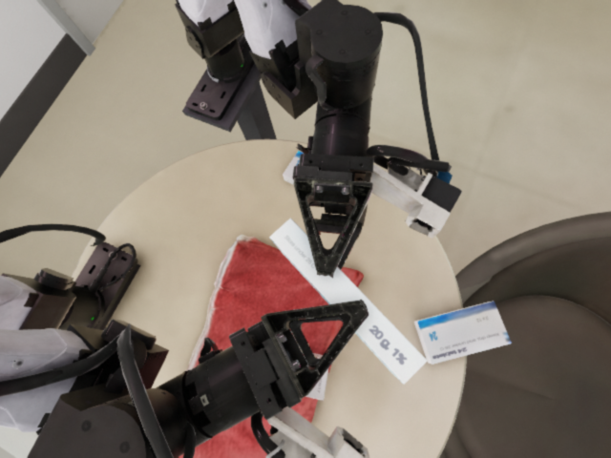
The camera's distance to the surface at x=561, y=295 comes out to 0.765 metres.
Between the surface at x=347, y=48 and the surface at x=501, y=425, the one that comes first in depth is the surface at x=347, y=48.
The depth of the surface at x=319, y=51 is 0.266 metres.
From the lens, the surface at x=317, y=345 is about 0.463 metres away.
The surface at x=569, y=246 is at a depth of 0.731 metres.
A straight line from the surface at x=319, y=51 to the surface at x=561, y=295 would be 0.803 metres long.
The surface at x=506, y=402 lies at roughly 0.716 metres from the camera.
